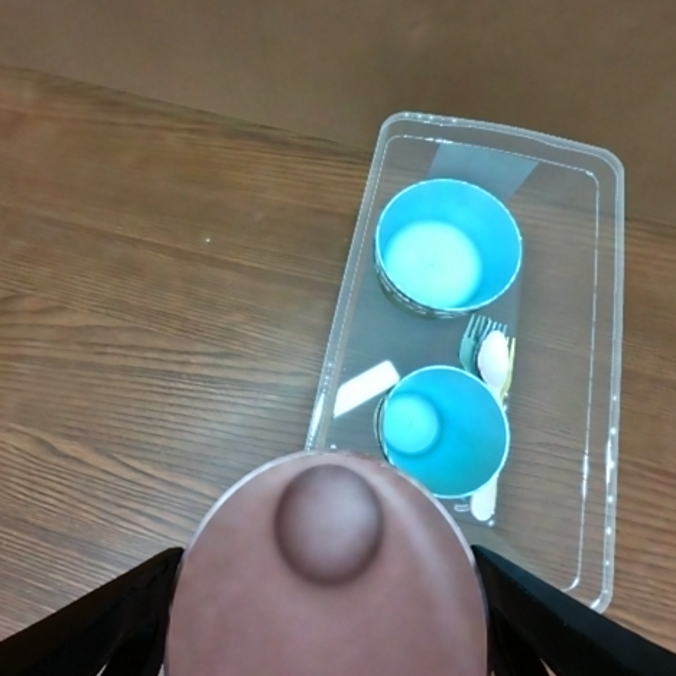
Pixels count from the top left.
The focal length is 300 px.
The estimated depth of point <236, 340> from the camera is 29 centimetres.
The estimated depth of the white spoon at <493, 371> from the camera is 28 centimetres.
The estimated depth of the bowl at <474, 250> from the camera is 30 centimetres.
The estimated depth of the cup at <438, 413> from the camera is 26 centimetres.
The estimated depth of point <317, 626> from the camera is 11 centimetres.
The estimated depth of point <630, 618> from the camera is 25 centimetres.
